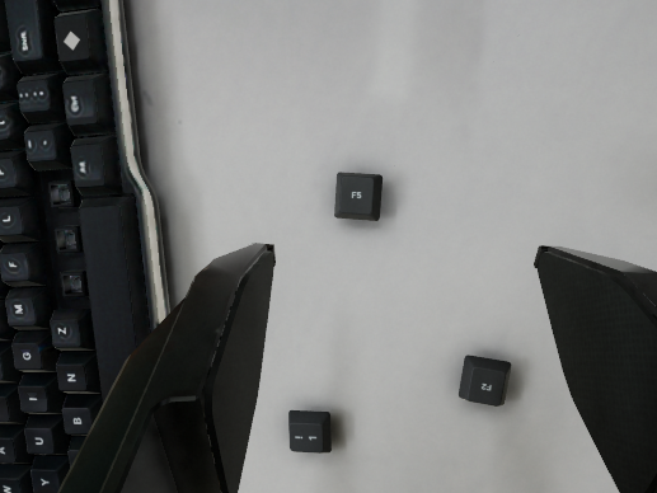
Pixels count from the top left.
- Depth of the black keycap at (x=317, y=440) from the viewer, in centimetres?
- Approximately 19.9cm.
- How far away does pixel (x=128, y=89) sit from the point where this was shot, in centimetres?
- Pixel (x=128, y=89) sits about 19.8cm away.
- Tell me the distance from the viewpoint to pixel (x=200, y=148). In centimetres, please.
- It's about 20.5cm away.
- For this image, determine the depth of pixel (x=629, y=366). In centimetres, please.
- Approximately 7.2cm.
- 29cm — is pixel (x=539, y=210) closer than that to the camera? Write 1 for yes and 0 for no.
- 1
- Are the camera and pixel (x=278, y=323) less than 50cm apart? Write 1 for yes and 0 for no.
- 1
